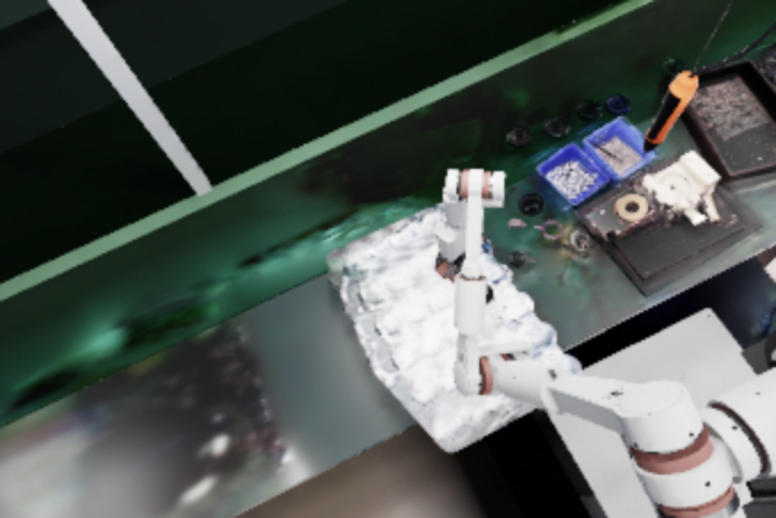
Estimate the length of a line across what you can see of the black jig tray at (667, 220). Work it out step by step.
Actual span ≈ 33.5 cm
Opposite edges: (609, 255), (721, 186)
Apparent span = √((721 - 609)² + (255 - 186)²) = 132 px
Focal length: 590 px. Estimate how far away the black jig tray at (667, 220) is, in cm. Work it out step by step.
Distance from the camera = focal length · actual span / apparent span = 590 · 33.5 / 132 = 149.7 cm
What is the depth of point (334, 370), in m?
1.388
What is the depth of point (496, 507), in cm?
147.9
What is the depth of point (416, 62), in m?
1.763
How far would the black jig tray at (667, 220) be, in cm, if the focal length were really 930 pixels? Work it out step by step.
Distance from the camera = focal length · actual span / apparent span = 930 · 33.5 / 132 = 236.0 cm
